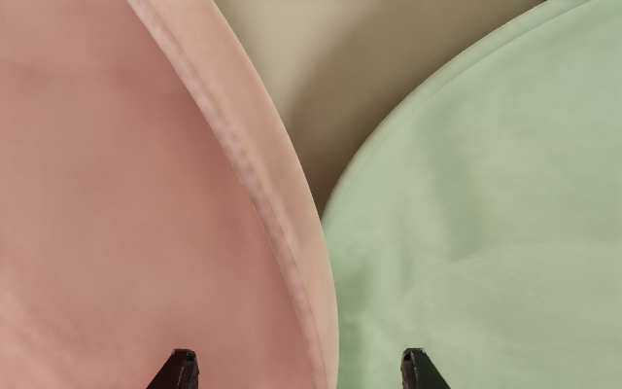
Subtracting the depth of the point at (440, 1) from that of the point at (108, 189) gives 0.04 m.
From the lens, the point at (29, 95) is about 0.16 m away.
Measured in 3D, the distance from the point at (108, 189) to the point at (328, 29) is 0.06 m.
The distance separating the point at (341, 270) and the point at (384, 233) is roughly 0.01 m.
The distance from the camera to the point at (328, 29) is 0.14 m.
The point at (341, 270) lies at roughly 0.14 m from the camera.
The camera sees the point at (333, 114) at a depth of 0.15 m.
From the lens, the point at (384, 233) is about 0.15 m away.
